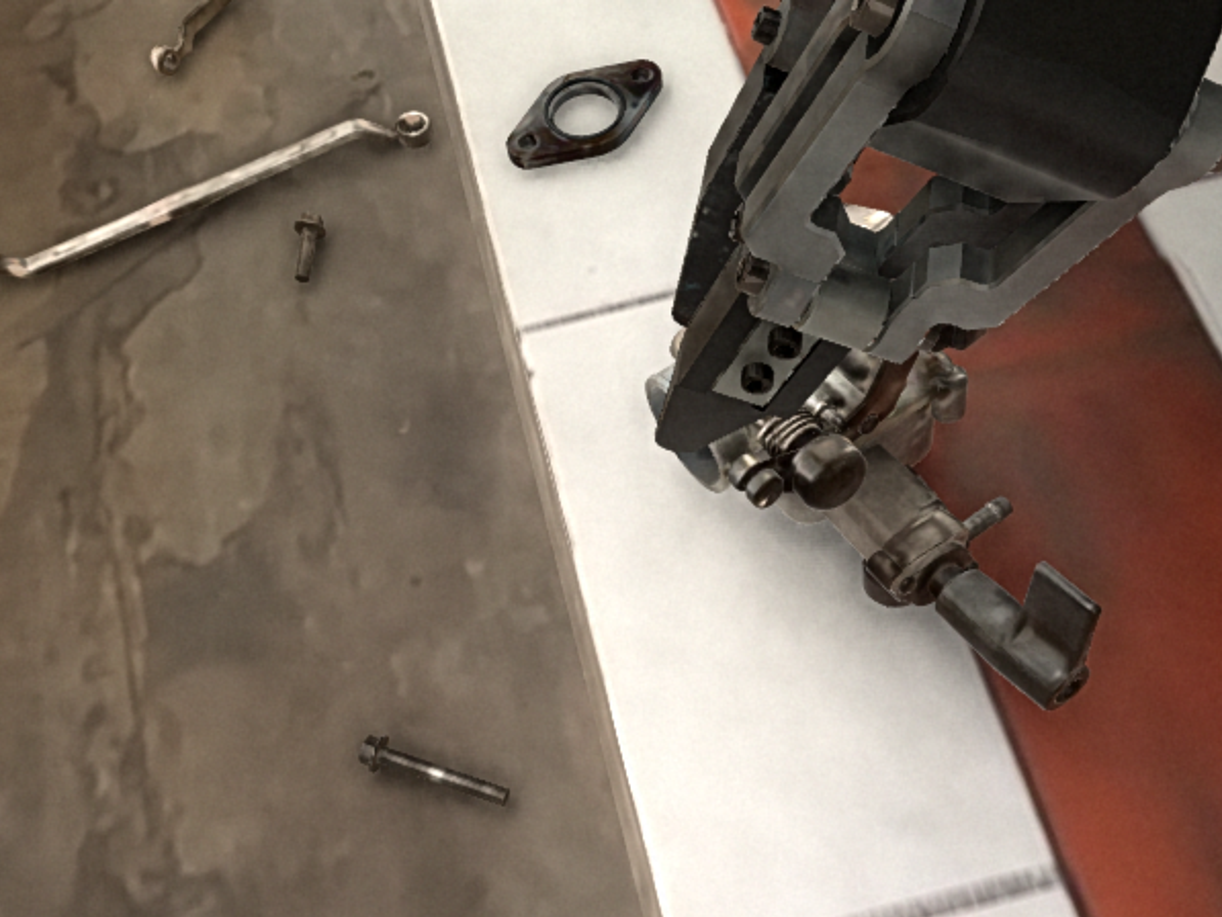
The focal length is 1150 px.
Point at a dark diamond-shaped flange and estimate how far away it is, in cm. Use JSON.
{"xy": [596, 80], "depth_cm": 40.9}
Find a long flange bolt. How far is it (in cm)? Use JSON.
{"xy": [373, 756], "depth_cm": 34.9}
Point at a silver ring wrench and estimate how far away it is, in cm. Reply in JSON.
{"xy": [179, 199], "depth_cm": 44.7}
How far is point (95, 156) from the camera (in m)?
0.475
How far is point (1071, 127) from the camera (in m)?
0.110
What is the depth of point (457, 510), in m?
0.394
